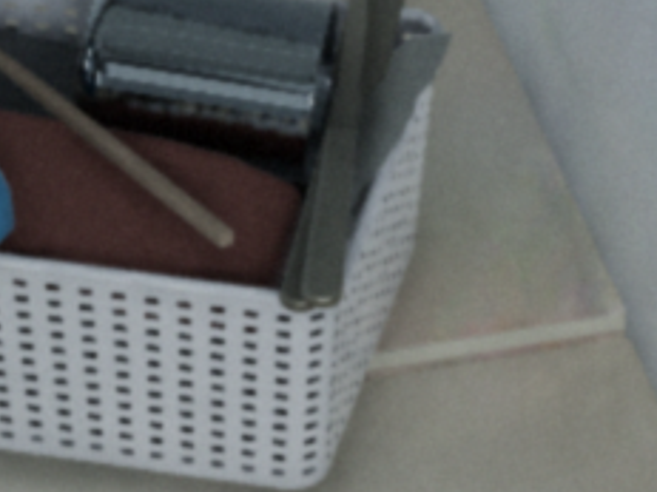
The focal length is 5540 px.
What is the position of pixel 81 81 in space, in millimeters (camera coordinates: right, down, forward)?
(-84, -56, 1878)

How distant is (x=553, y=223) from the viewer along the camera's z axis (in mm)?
1990

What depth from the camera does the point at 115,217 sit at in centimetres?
185.2

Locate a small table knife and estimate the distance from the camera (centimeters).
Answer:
(334, 191), 183.7 centimeters

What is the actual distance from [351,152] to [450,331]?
110 mm

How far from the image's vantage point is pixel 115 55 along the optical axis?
1873 mm

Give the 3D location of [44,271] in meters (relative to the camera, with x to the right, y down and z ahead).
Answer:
(-0.094, 0.008, 1.827)

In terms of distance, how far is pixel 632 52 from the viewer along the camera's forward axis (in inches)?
74.15

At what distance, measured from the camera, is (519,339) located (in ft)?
6.371

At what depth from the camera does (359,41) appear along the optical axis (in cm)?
191.3

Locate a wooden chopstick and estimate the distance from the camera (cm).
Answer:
[152, 180], 183.7 cm

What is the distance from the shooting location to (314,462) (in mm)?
1866

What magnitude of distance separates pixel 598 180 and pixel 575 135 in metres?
0.030

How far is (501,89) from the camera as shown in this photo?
2057 millimetres

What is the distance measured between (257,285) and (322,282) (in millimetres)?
48

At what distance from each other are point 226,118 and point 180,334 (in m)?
0.078

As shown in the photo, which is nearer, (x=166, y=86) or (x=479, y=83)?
(x=166, y=86)
